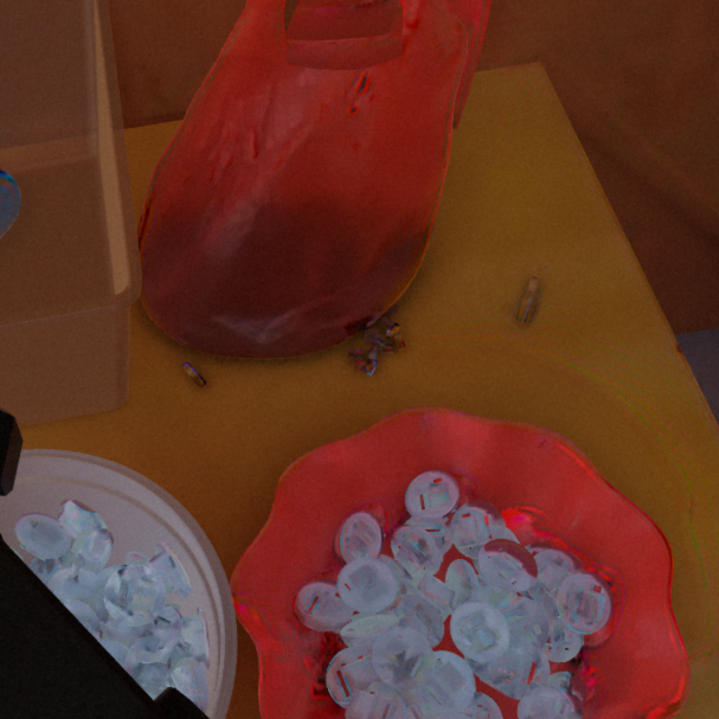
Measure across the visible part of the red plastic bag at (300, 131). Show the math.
Physical span ≈ 17.0 cm
Opposite edges: (190, 102), (447, 170)
Apparent span = √((447 − 190)² + (170 − 102)²) = 266 px
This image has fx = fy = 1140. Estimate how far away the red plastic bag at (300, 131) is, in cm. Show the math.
Distance from the camera = focal length × physical span ÷ apparent span = 1140 × 17.0 ÷ 266 = 72.9 cm
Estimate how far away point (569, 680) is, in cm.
61.9
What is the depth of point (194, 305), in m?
0.765
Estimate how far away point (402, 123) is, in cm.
68.2
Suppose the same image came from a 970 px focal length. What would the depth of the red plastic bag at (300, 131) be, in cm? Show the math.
Distance from the camera = focal length × physical span ÷ apparent span = 970 × 17.0 ÷ 266 = 62.0 cm
